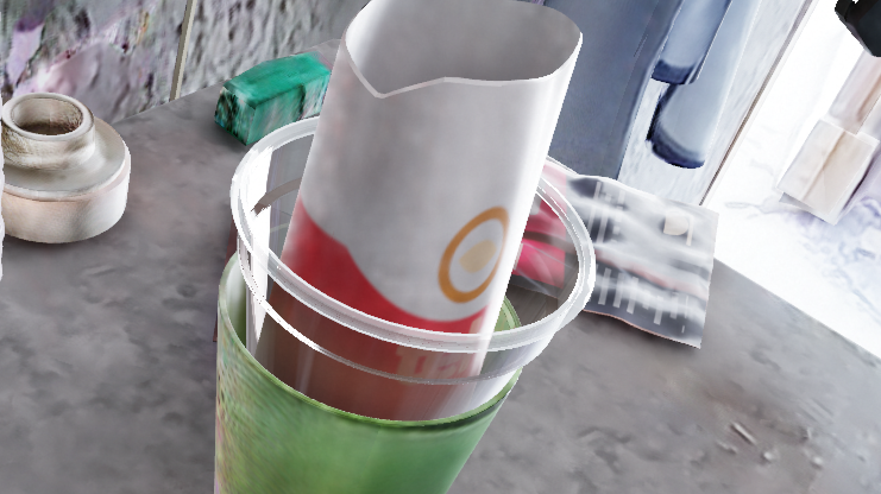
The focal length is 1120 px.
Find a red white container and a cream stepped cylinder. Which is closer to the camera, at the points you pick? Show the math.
Red white container: pixel (401, 210), depth: about 19.9 cm
Cream stepped cylinder: pixel (55, 139), depth: about 35.2 cm
Depths: 19.9 < 35.2
Closer to the camera: red white container
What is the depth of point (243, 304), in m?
0.257
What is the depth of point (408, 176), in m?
0.194
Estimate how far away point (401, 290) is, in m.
0.209
